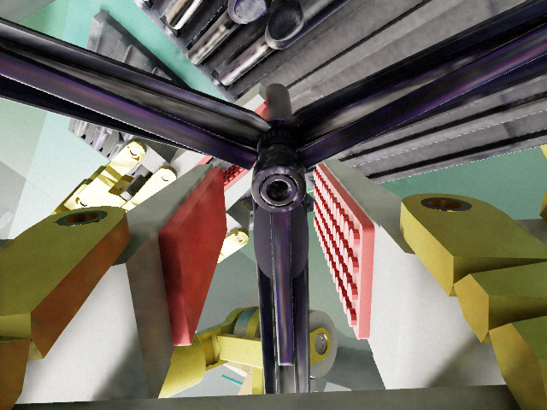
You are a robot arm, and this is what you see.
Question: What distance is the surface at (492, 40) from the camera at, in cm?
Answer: That's 9.7 cm.

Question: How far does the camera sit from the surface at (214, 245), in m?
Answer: Roughly 0.088 m.

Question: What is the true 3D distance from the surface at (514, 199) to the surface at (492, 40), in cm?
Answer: Somewhere around 147.4 cm.

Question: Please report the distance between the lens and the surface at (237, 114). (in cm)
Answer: 12.8 cm, roughly.

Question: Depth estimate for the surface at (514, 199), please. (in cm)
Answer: Looks like 130.7 cm.

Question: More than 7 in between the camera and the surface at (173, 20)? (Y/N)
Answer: Y

